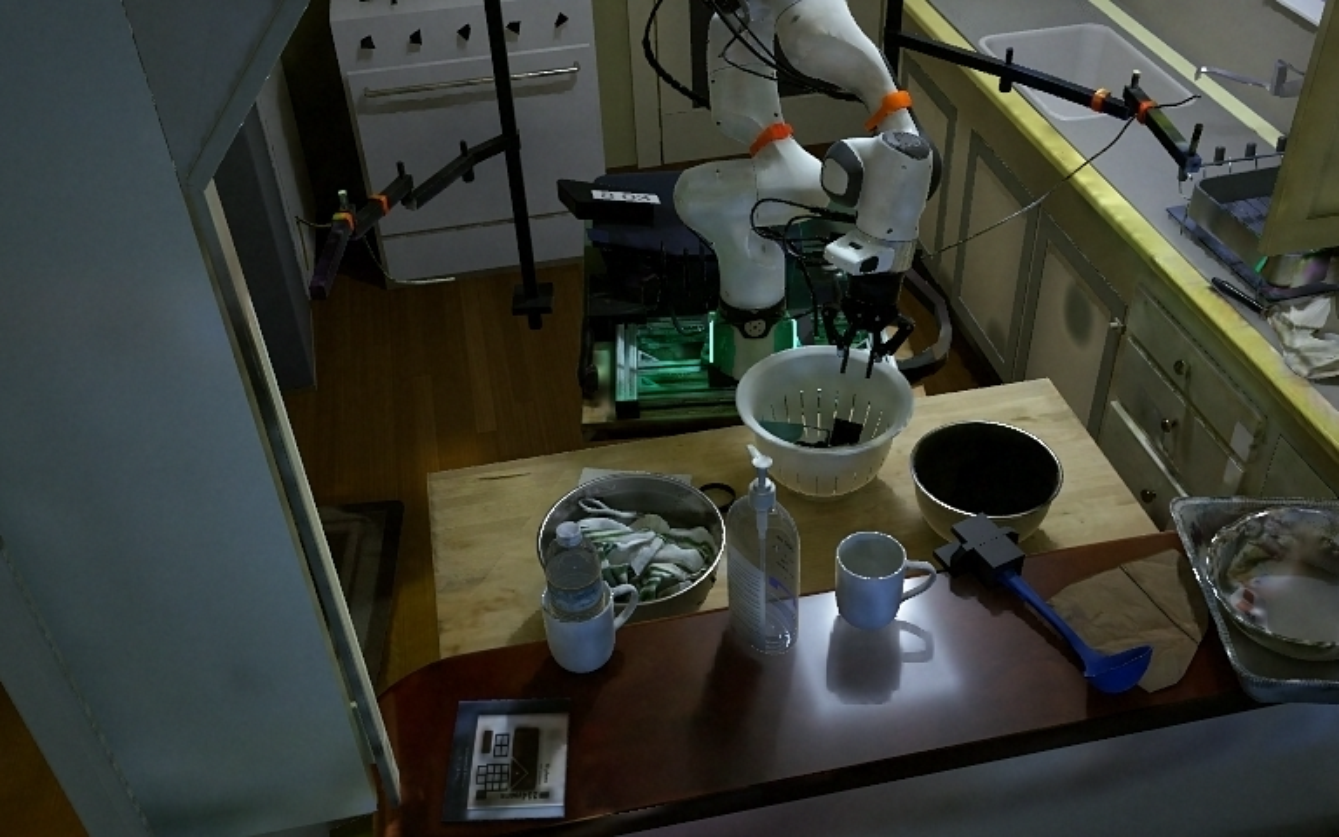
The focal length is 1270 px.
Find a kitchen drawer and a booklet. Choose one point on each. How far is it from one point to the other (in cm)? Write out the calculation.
Kitchen drawer: at (1188, 450), depth ≈ 252.1 cm
Booklet: at (513, 764), depth ≈ 141.0 cm
Offset in the image plane ≈ 124.0 cm
Depth offset = 252.1 − 141.0 = 111.1 cm
Total distance = √(offset in the image plane² + depth offset²) = √(124.0² + 111.1²) = 166.5 cm
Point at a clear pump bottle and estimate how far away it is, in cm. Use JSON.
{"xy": [754, 586], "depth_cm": 145.5}
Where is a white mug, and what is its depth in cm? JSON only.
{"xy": [598, 639], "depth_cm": 146.9}
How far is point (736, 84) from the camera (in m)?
2.02
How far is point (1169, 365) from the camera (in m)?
2.53
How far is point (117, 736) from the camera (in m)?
1.23
